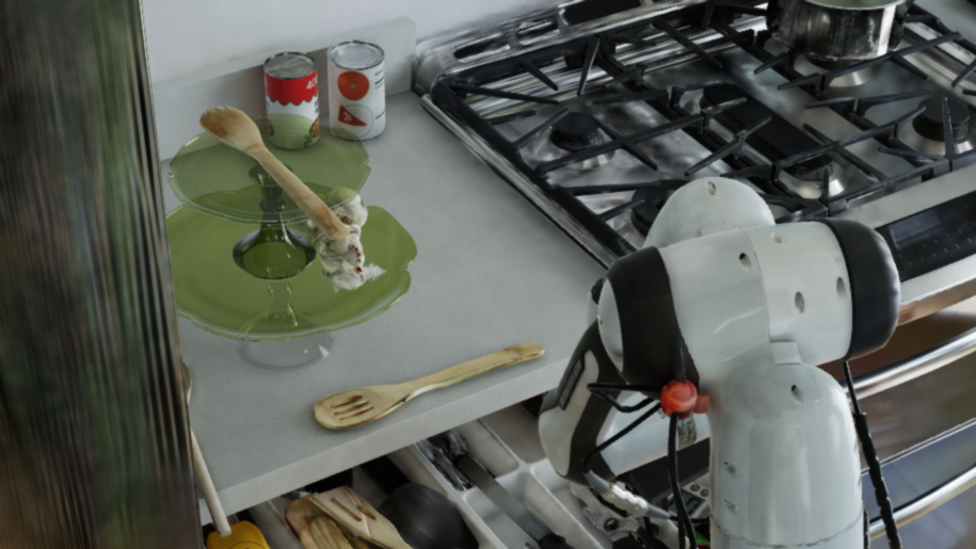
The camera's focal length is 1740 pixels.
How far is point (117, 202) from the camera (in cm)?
128.6
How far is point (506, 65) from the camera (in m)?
2.453
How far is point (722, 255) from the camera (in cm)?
122.0
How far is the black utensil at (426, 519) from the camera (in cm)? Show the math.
Physical size ≈ 9.9 cm
Edge pixels: (396, 489), (455, 548)
Apparent size = sqrt((455 - 396)^2 + (548 - 489)^2) = 83 px
Depth = focal length * physical size / apparent size = 1740 * 9.9 / 83 = 207.5 cm
